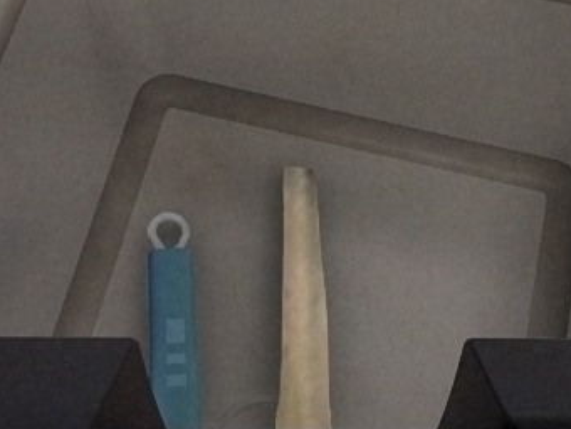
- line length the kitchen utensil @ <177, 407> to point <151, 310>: 2.8 centimeters
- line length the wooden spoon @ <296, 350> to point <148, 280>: 4.8 centimeters
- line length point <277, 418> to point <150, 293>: 5.0 centimeters
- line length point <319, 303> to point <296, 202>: 3.1 centimeters
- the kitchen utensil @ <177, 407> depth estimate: 15.3 centimeters
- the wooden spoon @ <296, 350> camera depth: 15.3 centimeters
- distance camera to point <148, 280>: 16.4 centimeters
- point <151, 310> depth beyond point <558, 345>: 11.2 centimeters
